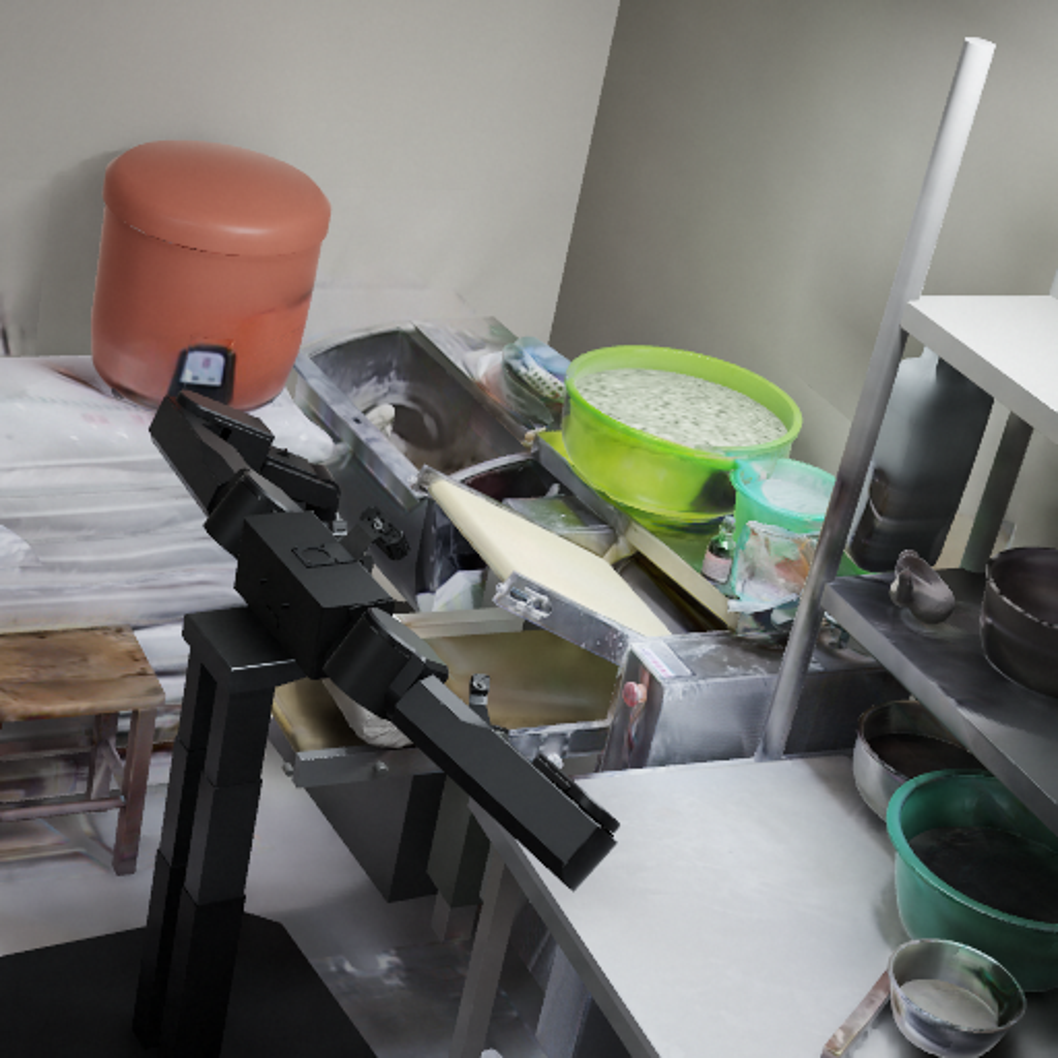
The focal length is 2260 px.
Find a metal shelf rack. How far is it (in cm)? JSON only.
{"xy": [1019, 335], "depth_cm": 314.3}
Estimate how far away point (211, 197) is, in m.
4.05
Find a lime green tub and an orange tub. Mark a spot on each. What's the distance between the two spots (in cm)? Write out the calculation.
Lime green tub: pixel (643, 455), depth ≈ 378.3 cm
Orange tub: pixel (184, 317), depth ≈ 408.6 cm
Gap in the image plane ≈ 85.3 cm
Depth gap = 408.6 − 378.3 = 30.3 cm
Distance = √(gap in the image plane² + depth gap²) = √(85.3² + 30.3²) = 90.5 cm
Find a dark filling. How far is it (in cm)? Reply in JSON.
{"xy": [970, 837], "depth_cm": 328.9}
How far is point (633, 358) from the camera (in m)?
4.10
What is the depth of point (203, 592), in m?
4.31
